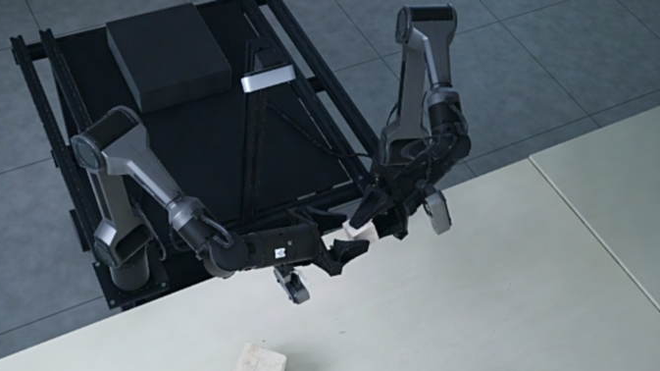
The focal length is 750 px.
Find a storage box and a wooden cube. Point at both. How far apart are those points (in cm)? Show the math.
Storage box: at (186, 64), depth ≈ 179.8 cm
Wooden cube: at (355, 235), depth ≈ 121.4 cm
Difference across the image ≈ 53.4 cm
Depth difference = 179.8 - 121.4 = 58.4 cm
Straight-line distance = √(difference across the image² + depth difference²) = √(53.4² + 58.4²) = 79.1 cm
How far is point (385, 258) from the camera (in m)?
1.597
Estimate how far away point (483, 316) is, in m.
1.534
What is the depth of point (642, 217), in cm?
170.2
